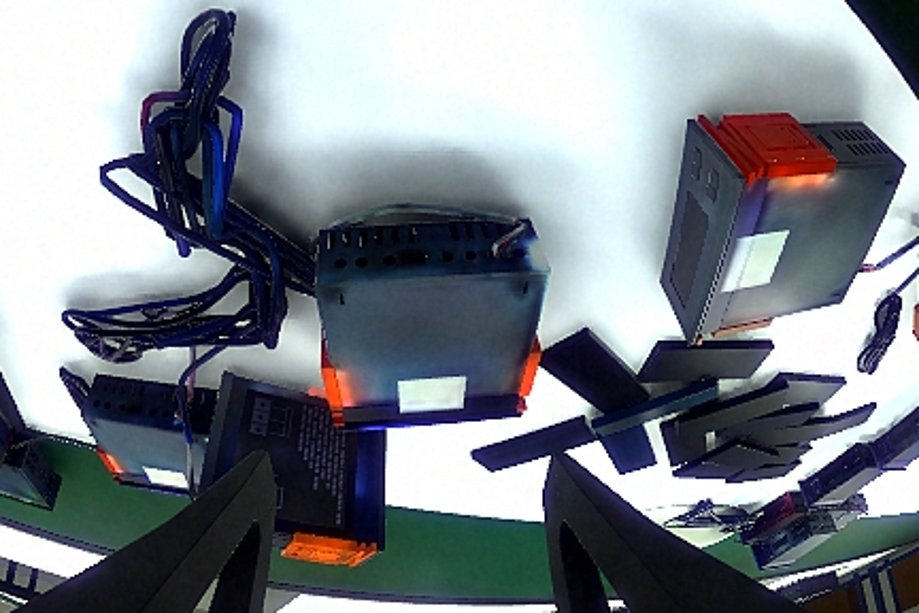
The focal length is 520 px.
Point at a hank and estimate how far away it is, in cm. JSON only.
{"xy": [218, 50], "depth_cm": 10.4}
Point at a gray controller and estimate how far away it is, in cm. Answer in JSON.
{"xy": [381, 339], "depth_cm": 17.3}
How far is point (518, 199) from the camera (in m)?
0.168
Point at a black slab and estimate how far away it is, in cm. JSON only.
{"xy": [569, 365], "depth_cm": 23.3}
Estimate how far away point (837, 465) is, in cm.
37.3
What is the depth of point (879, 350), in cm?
22.0
